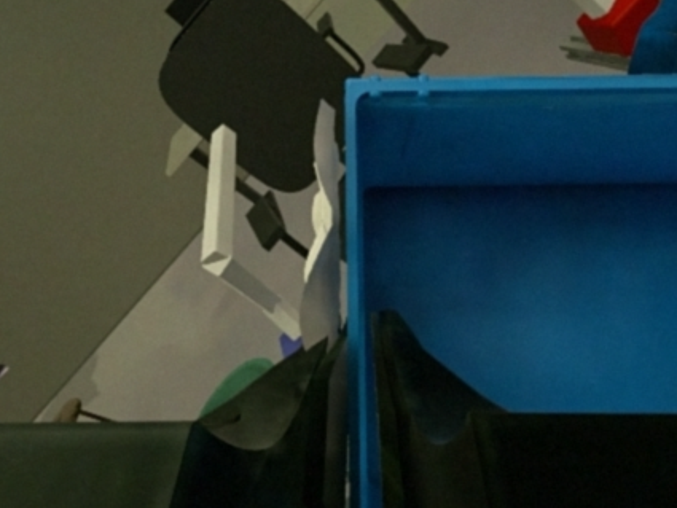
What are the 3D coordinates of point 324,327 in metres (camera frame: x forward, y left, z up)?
(0.121, 0.003, -0.017)

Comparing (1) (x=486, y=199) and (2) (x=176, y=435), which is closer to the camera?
(2) (x=176, y=435)

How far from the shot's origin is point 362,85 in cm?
12.4

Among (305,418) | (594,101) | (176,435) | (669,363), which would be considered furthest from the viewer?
(669,363)

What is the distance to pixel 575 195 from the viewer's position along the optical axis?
22.4 cm

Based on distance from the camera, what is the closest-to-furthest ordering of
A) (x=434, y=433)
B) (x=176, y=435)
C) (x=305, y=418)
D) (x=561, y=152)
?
(x=176, y=435) → (x=434, y=433) → (x=305, y=418) → (x=561, y=152)

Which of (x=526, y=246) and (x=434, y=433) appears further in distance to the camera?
(x=526, y=246)

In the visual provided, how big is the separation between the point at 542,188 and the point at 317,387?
6.95 inches

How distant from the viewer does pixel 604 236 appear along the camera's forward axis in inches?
8.75

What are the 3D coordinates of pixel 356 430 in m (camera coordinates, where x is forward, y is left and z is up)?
(0.118, -0.004, -0.039)

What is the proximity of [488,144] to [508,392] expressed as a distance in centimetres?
11.1

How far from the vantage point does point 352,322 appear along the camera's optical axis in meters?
0.120

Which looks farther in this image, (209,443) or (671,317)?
(671,317)

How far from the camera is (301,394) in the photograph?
88 mm

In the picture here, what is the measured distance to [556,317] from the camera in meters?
0.221

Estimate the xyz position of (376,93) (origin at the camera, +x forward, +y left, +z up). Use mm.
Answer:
(124, -10, 40)

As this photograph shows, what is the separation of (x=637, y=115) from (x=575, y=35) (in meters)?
0.671

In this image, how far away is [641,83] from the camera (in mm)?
121

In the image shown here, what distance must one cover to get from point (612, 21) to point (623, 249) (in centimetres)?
47.7

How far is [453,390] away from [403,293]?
13.7 cm

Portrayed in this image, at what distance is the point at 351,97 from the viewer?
0.124m

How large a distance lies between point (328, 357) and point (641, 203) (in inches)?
7.45

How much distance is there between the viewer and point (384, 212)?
0.746ft
